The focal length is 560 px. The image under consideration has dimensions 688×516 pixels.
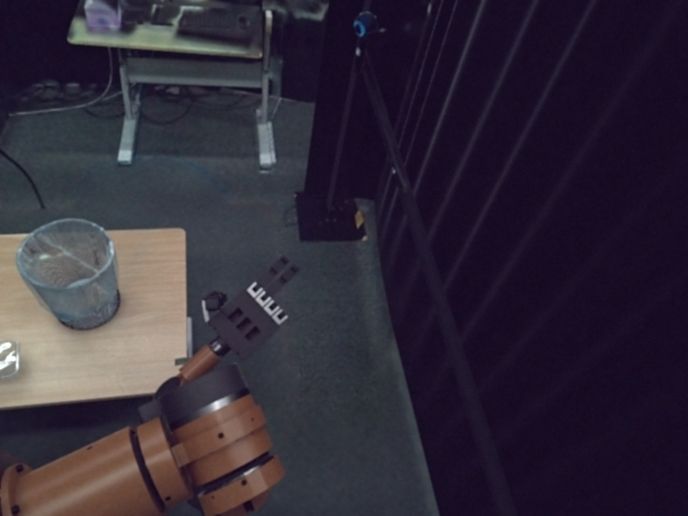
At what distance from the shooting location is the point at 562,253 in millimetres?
1240

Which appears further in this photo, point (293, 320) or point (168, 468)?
point (293, 320)

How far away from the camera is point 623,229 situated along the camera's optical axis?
3.413 feet

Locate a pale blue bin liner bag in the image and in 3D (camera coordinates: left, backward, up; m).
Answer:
(70, 288), at (0.704, -1.436, -0.080)

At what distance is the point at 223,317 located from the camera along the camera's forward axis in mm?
1298

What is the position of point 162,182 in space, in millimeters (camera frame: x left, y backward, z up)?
(927, -2851, 387)

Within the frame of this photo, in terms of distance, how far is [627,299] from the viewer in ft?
3.470

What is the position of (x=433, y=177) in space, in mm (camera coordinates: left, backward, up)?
(-310, -1939, 279)

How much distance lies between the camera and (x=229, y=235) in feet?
8.912

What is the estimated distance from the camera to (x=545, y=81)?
1.284 meters

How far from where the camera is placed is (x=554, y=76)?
1.221m

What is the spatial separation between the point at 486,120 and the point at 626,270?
0.636 m

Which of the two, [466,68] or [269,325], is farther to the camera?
[466,68]

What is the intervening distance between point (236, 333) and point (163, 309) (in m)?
0.546

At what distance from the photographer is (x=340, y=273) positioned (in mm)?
2679

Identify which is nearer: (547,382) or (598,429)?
(598,429)

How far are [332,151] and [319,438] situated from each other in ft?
4.255

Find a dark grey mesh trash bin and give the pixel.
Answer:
(119,301)

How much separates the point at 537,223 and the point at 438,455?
1064 millimetres
